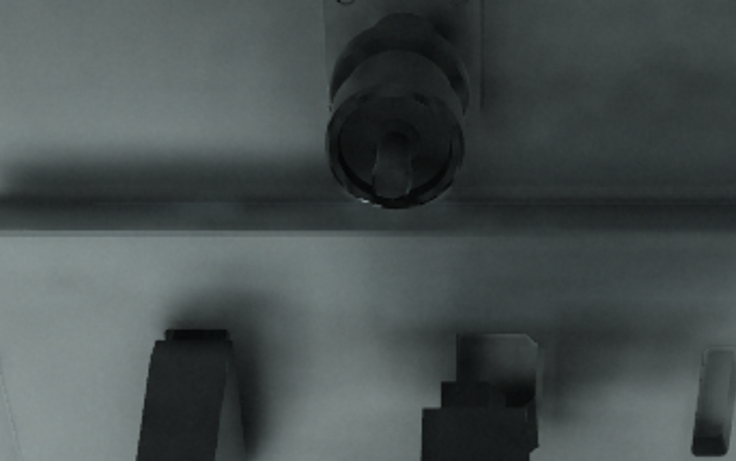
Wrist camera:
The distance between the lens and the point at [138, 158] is 15.9cm.
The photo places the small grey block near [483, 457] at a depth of 14.3cm.
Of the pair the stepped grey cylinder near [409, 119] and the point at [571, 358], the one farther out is the point at [571, 358].
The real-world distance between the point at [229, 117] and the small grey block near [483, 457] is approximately 4.9cm.
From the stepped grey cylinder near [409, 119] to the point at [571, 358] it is 4.8cm.
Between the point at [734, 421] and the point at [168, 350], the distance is 7.1cm.
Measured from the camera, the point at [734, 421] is 16.4cm away.
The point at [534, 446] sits 16.8cm from the camera.
